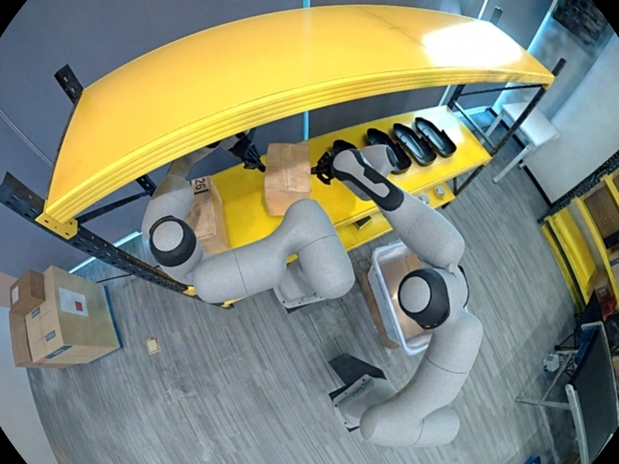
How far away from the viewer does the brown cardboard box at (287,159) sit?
I'd say 92.4 centimetres.
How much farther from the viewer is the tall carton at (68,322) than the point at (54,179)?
by 69.1 centimetres
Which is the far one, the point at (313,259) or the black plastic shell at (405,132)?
My answer is the black plastic shell at (405,132).
